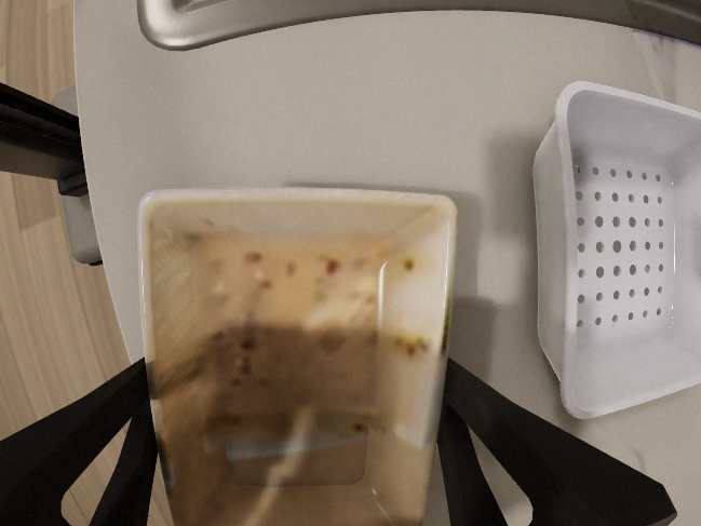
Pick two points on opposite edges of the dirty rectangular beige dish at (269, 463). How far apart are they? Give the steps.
Actual size ~ 8.2 cm
Edges: (146, 371), (446, 371)
Apparent size = 446 - 146 = 300 px
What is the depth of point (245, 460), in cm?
12.6
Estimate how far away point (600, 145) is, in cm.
14.1
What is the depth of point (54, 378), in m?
1.078
